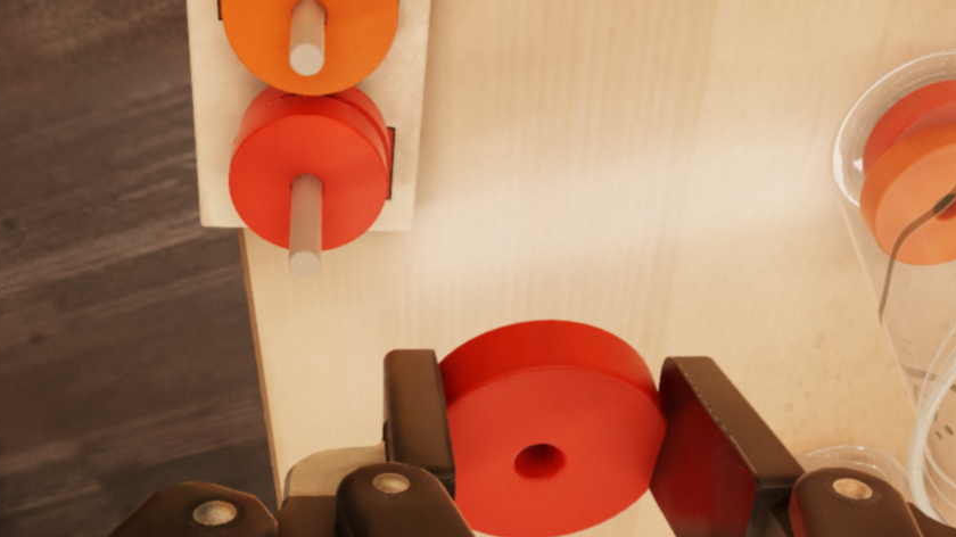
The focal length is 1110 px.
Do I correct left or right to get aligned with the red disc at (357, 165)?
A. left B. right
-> A
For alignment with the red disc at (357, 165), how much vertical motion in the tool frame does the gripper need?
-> Up by 1.1 cm
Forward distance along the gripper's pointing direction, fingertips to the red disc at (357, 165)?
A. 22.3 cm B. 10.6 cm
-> B
